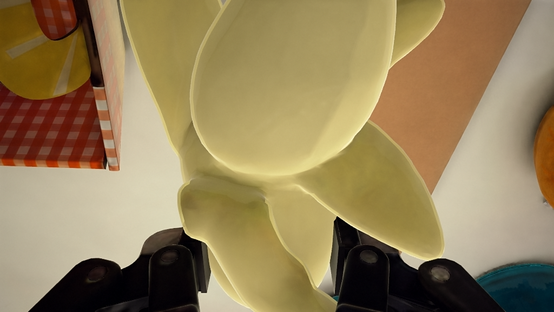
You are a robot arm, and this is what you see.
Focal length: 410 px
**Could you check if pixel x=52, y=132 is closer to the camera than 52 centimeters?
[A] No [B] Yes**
B

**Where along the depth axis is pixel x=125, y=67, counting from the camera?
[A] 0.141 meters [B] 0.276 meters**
B

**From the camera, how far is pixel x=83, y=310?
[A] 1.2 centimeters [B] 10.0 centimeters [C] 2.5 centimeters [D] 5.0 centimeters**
B

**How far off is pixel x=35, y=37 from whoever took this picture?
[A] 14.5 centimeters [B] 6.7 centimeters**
A

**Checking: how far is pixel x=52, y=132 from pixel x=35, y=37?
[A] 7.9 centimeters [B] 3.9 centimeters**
A

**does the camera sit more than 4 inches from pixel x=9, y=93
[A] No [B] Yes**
B

